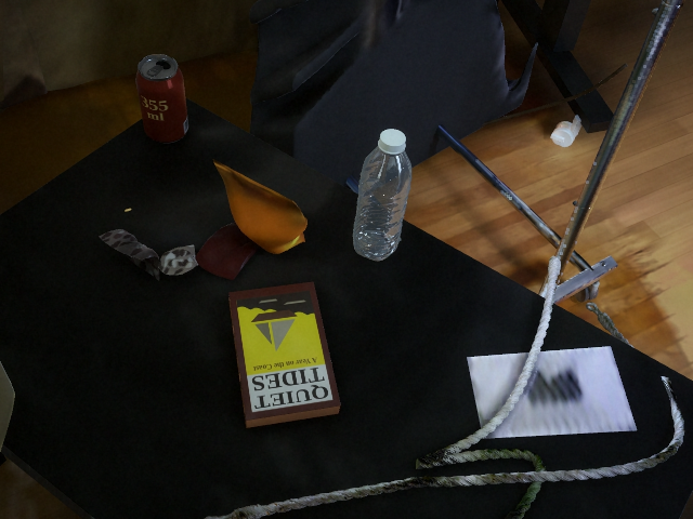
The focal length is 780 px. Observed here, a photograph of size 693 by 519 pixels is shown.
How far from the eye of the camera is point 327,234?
1.065 meters

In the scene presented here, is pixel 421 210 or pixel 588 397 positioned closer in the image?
pixel 588 397

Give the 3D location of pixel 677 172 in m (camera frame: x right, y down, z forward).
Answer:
(0.785, -0.207, 1.850)

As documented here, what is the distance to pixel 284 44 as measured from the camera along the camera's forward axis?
1382 mm

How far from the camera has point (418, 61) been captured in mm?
1505

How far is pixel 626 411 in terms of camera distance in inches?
35.95

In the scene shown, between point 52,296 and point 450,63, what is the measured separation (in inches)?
37.60

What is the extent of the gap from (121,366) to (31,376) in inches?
3.96

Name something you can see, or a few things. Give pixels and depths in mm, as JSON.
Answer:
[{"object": "yellow book", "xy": [303, 375], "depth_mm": 900}, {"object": "clothes hanging rack", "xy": [642, 66], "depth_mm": 1017}, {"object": "crumpled golden-brown wrapper", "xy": [263, 217], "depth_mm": 980}, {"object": "clear water bottle", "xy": [381, 168], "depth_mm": 917}, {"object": "paper card", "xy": [603, 407], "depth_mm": 916}, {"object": "white rope", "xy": [437, 456], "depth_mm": 854}]

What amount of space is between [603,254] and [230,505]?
1.114 metres

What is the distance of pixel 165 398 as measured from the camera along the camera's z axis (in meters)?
0.892

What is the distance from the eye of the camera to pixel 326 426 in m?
0.883

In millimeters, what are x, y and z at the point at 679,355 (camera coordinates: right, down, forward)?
(648, 186, 1517)

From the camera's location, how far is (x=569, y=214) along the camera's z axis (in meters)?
1.732

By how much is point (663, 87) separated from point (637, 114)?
0.154 metres

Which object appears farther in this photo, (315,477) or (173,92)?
(173,92)

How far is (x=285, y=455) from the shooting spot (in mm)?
858

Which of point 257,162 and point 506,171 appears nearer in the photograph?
point 257,162
